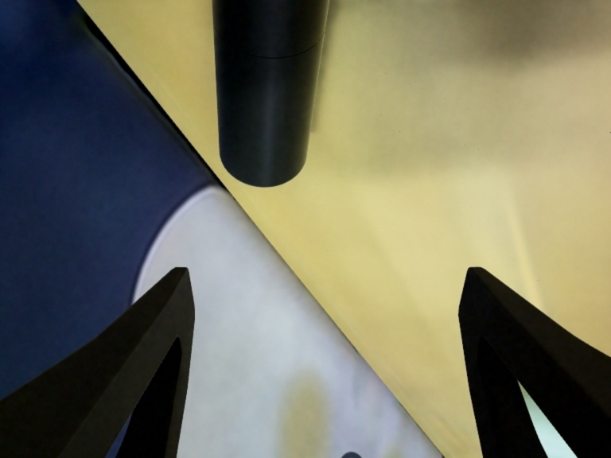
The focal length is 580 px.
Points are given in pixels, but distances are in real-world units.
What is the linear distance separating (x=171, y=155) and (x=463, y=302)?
6.74 inches

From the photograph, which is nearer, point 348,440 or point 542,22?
point 542,22

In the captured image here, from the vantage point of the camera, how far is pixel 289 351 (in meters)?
0.340

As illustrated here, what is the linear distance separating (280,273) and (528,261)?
0.136m

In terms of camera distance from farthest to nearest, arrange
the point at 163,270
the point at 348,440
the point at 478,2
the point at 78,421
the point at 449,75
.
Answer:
1. the point at 348,440
2. the point at 163,270
3. the point at 449,75
4. the point at 478,2
5. the point at 78,421

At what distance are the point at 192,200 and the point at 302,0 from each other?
0.136m

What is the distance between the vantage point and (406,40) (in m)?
0.196

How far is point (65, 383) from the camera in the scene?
0.250 feet

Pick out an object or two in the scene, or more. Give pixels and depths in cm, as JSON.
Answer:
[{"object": "black microphone", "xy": [262, 48], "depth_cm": 16.5}]

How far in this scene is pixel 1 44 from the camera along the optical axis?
19.9 cm

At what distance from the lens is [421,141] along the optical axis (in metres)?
0.233

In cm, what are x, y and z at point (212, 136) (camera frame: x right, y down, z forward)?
(-4.2, -4.2, 26.1)

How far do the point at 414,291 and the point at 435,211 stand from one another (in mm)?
76

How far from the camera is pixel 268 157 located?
0.685ft

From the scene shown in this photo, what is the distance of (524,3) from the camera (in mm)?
176

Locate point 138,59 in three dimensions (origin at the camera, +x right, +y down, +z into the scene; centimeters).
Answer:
(-6.8, -6.9, 23.3)

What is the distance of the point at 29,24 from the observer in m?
0.209
